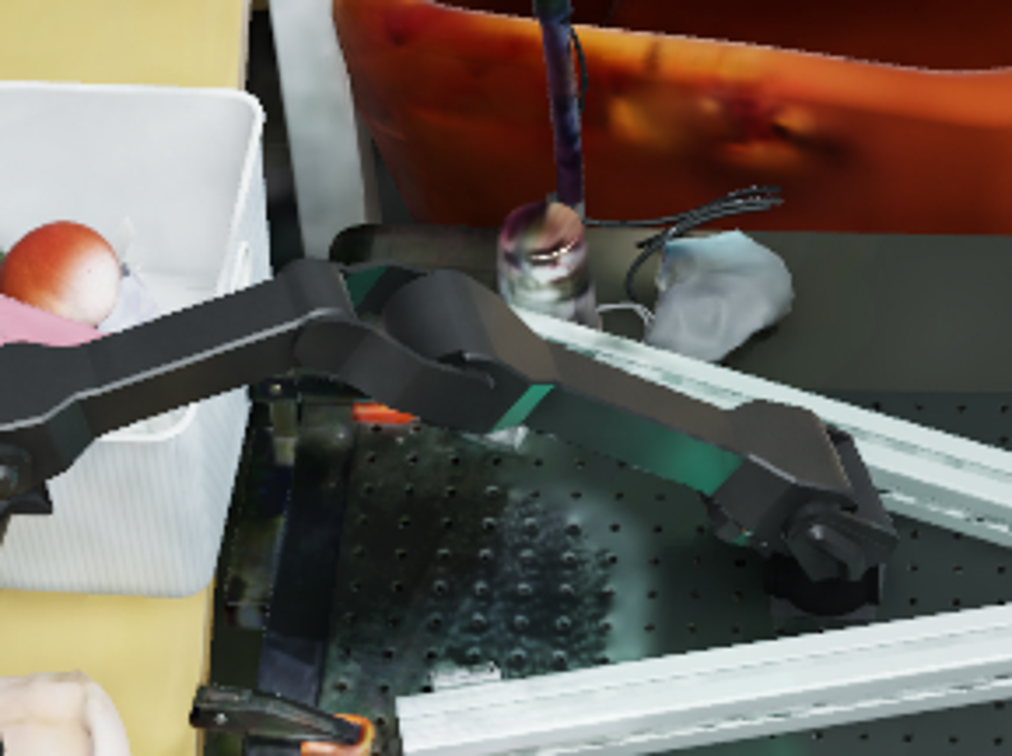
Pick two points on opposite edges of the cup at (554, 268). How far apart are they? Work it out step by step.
Real size ≈ 5.7 cm
Edges: (497, 279), (587, 262)
Apparent size = √((587 - 497)² + (279 - 262)²) = 92 px
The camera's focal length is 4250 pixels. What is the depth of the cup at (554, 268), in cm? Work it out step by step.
Depth = focal length × real size / apparent size = 4250 × 5.7 / 92 = 263.3 cm
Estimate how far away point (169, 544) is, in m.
2.55
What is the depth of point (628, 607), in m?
2.52
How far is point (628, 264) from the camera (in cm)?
270.5
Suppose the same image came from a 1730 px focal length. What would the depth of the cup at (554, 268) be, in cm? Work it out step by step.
Depth = focal length × real size / apparent size = 1730 × 5.7 / 92 = 107.2 cm
